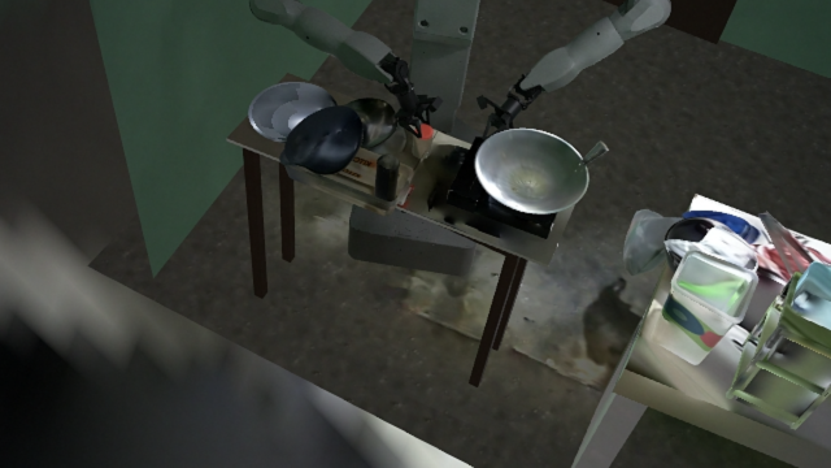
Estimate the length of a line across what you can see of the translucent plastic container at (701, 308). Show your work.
Real size ≈ 18.6 cm
Opposite edges: (667, 295), (738, 323)
Size in the image = sqrt((738 - 667)^2 + (323 - 295)^2) = 76 px
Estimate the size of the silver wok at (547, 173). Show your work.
Real size ≈ 33.6 cm
Opposite edges: (475, 161), (589, 181)
Size in the image = sqrt((589 - 475)^2 + (181 - 161)^2) = 116 px
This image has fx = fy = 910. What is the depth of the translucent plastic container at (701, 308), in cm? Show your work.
Depth = focal length * real size / size in the image = 910 * 18.6 / 76 = 222.7 cm
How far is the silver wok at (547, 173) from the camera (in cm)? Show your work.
Depth = focal length * real size / size in the image = 910 * 33.6 / 116 = 263.6 cm
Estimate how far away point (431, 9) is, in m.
2.673
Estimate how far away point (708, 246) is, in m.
2.559
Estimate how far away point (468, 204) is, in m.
2.714
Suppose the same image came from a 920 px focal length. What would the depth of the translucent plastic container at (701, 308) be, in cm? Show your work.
Depth = focal length * real size / size in the image = 920 * 18.6 / 76 = 225.2 cm
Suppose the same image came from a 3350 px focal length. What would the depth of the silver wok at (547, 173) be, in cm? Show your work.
Depth = focal length * real size / size in the image = 3350 * 33.6 / 116 = 970.3 cm
